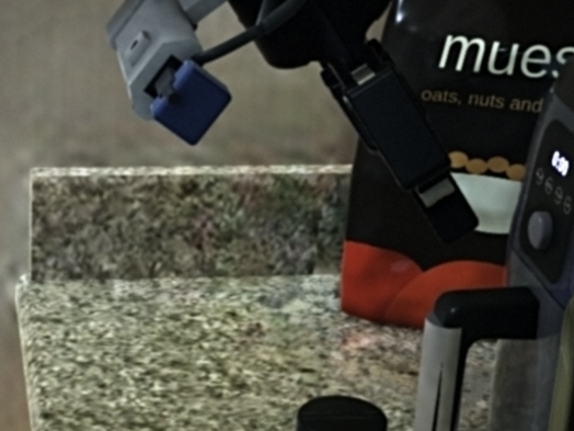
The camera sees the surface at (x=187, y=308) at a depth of 1.54 m.
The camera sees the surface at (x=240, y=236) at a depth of 1.59 m.
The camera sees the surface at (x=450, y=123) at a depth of 1.45 m.
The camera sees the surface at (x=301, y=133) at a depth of 1.58 m.
